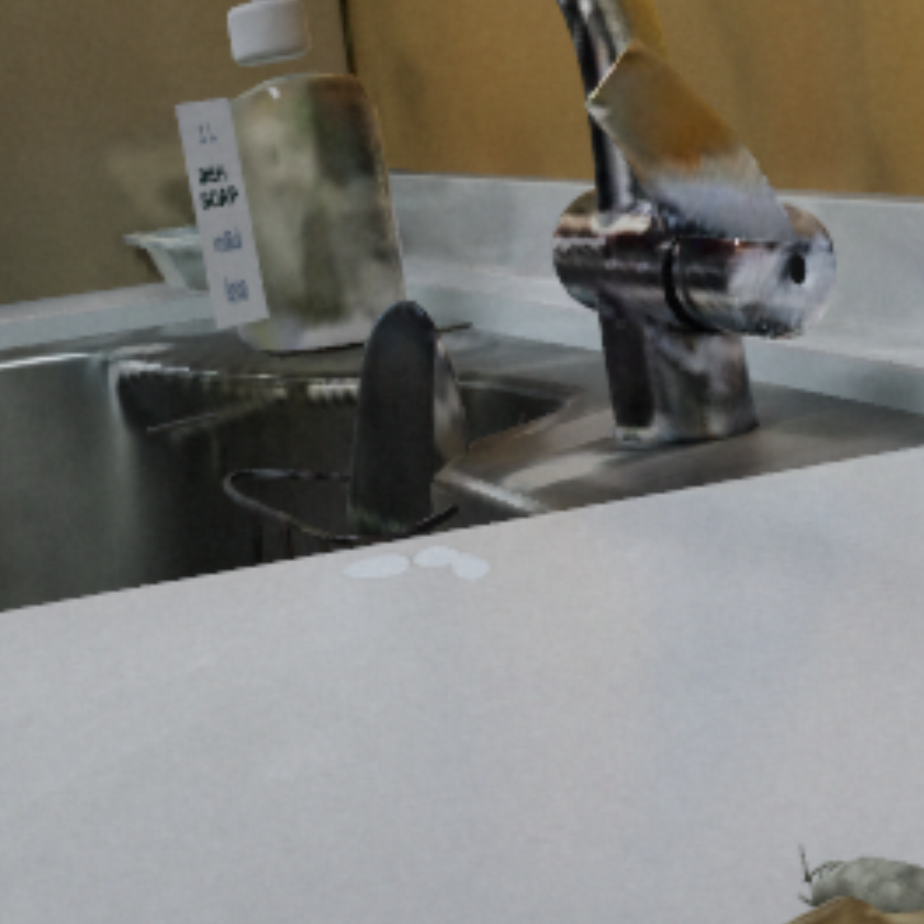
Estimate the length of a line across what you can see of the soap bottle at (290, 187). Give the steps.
Actual size ≈ 12.8 cm
Edge pixels: (270, 81), (320, 346)
Apparent size = sqrt((320 - 270)^2 + (346 - 81)^2) = 270 px
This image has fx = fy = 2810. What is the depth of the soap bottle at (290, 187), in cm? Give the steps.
Depth = focal length * actual size / apparent size = 2810 * 12.8 / 270 = 133.2 cm
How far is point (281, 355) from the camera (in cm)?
136.9
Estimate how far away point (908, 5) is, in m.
1.025
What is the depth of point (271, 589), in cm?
69.9
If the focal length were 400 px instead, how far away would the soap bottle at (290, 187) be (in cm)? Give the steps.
Depth = focal length * actual size / apparent size = 400 * 12.8 / 270 = 19.0 cm
